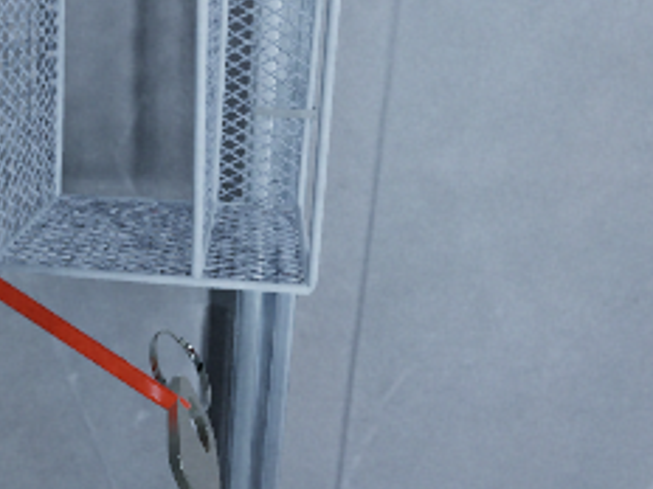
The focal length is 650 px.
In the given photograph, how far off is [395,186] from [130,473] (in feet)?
0.825

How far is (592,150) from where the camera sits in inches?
15.95

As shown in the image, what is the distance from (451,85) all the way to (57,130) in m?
0.211

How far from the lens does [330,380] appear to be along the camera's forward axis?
16.77 inches

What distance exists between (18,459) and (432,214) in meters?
0.304

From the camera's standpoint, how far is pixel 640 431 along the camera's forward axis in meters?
0.486

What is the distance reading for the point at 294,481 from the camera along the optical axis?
0.449 meters

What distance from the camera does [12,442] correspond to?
39.3 cm

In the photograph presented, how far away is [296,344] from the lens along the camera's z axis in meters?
0.411

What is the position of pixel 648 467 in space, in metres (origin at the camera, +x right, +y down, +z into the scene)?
(0.183, 0.139, 0.498)

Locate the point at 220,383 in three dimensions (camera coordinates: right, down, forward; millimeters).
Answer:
(-76, 87, 410)

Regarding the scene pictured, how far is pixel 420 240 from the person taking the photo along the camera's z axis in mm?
403

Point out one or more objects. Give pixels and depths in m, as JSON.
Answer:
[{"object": "key", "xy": [201, 465], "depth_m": 0.111}]

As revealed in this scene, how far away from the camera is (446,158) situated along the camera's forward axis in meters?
0.388
